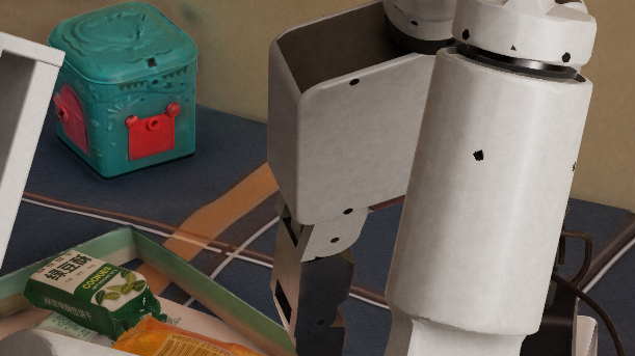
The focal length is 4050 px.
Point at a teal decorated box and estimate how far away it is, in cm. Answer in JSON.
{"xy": [112, 51], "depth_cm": 257.2}
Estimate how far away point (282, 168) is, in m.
2.026
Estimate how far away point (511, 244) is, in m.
1.824
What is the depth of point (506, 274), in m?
1.827
